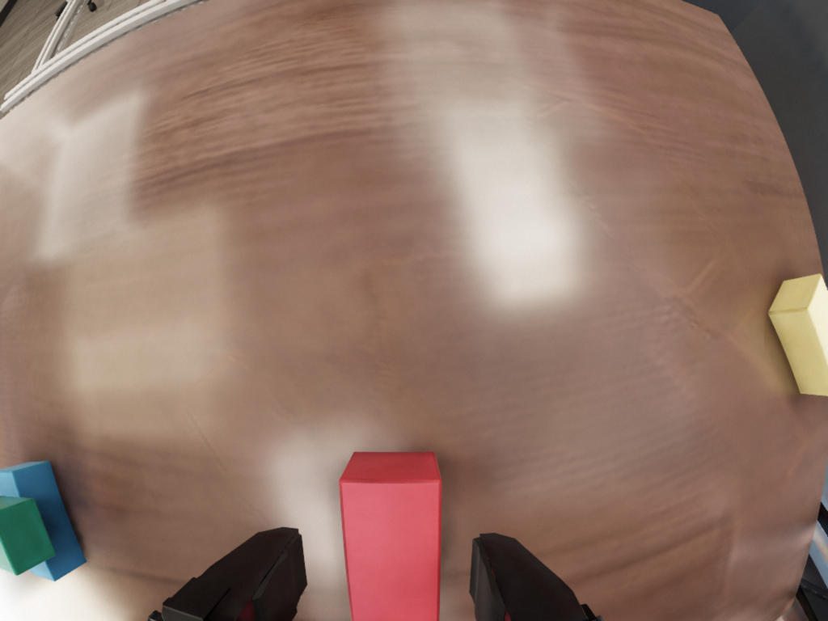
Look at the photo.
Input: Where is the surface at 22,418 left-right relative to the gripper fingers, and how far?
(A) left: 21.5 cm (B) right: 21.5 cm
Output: (A)
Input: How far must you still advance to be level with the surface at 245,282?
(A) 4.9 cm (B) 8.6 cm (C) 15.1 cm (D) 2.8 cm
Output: (D)
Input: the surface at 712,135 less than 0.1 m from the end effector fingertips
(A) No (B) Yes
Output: (A)
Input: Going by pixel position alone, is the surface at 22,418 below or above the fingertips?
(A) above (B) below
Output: (A)
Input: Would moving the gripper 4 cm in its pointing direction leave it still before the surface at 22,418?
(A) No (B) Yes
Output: (A)
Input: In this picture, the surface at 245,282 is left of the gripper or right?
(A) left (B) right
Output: (A)
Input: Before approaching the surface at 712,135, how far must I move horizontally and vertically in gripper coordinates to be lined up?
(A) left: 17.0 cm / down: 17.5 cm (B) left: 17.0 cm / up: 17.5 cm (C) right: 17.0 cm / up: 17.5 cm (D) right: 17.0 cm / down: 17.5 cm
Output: (C)
